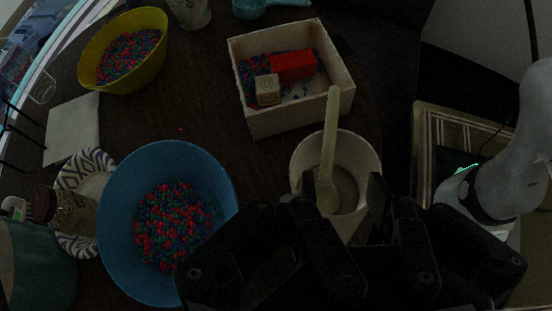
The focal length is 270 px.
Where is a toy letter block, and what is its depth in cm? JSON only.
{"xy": [267, 84], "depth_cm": 32.3}
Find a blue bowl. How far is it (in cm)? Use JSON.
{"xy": [109, 229], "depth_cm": 25.0}
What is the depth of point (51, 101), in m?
0.361
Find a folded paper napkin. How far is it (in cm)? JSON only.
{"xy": [64, 119], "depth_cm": 33.7}
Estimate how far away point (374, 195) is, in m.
0.156
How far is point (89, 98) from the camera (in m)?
0.354
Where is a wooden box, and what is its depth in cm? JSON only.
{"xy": [277, 40], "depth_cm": 35.1}
